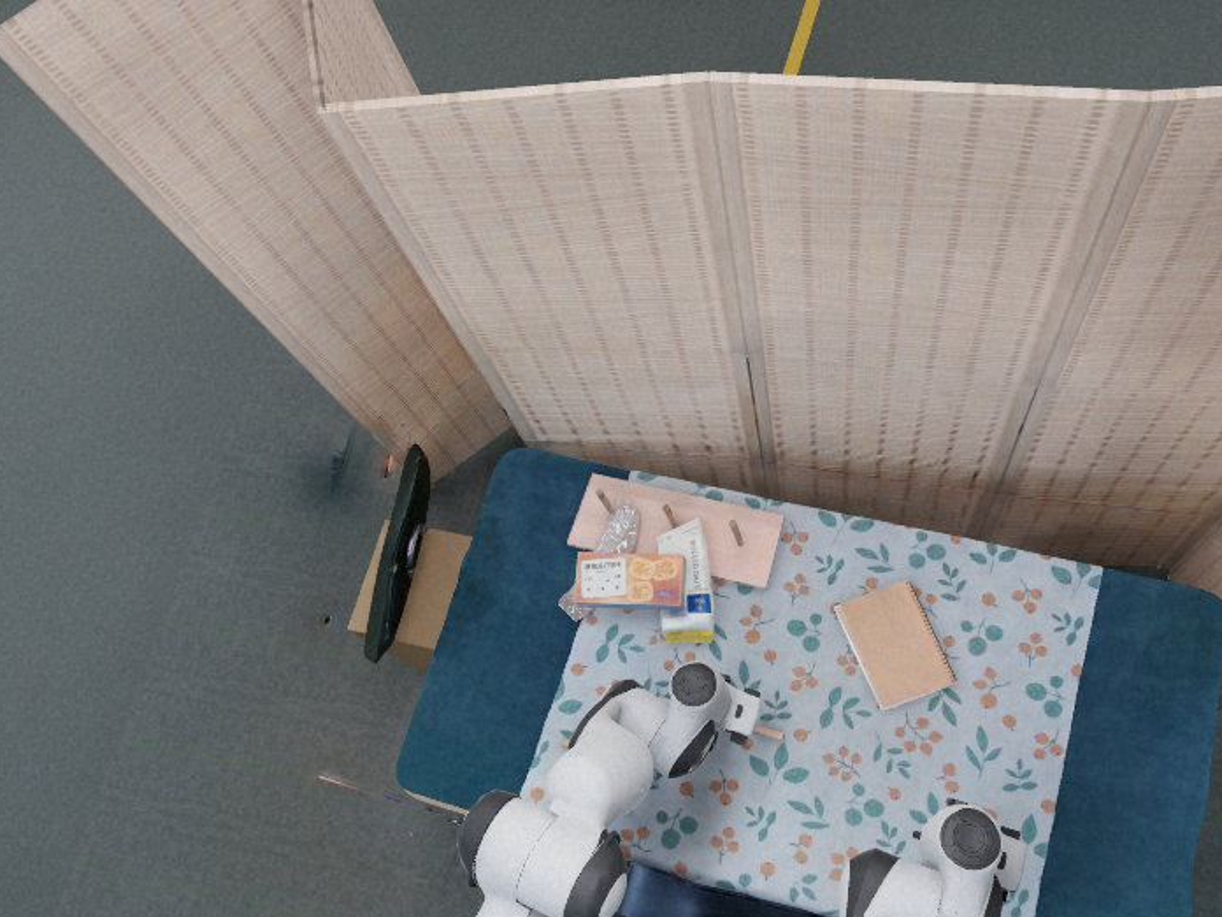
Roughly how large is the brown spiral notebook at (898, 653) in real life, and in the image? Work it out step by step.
True size ≈ 21.0 cm
Edge pixels: (870, 592), (919, 697)
Apparent size = √((919 - 870)² + (697 - 592)²) = 116 px
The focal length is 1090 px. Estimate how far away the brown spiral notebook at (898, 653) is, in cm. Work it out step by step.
Depth = focal length × true size / apparent size = 1090 × 21.0 / 116 = 197.3 cm
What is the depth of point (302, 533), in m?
3.095
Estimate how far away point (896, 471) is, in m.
2.284
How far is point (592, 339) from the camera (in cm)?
187.6
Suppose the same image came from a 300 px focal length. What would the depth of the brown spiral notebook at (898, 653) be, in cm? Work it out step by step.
Depth = focal length × true size / apparent size = 300 × 21.0 / 116 = 54.3 cm
